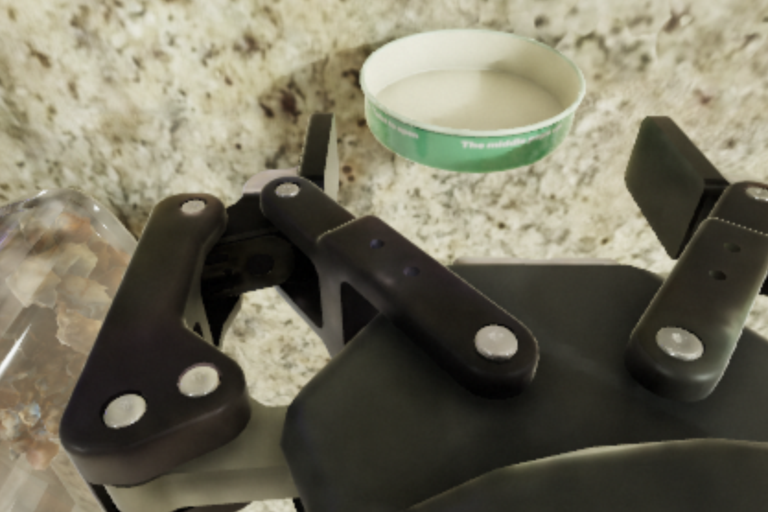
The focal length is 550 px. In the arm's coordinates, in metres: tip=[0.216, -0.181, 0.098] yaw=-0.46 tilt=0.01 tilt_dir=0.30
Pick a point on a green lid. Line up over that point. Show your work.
Green lid: at (437, 85)
Where the gripper would land: (455, 55)
Error right in the picture ≈ -0.008 m
Error up in the picture ≈ -0.007 m
Picture right, in the arm's axes = (cos(yaw), sin(yaw)) = (cos(-0.46), sin(-0.46)) = (0.896, -0.444)
Picture up, in the arm's axes = (-sin(yaw), cos(yaw)) = (0.444, 0.896)
Move = error right × picture right + error up × picture up = -0.008 × (0.896, -0.444) + (-0.007) × (0.444, 0.896) = (-0.010, -0.003) m
Goal = tip + move = (0.216, -0.181) + (-0.010, -0.003) = (0.206, -0.184) m
Distance to move = √((-0.010)² + (-0.003)²) = 0.010 m
Lined up before the move (within 0.02 m)? 0.010 < 0.02, so yes
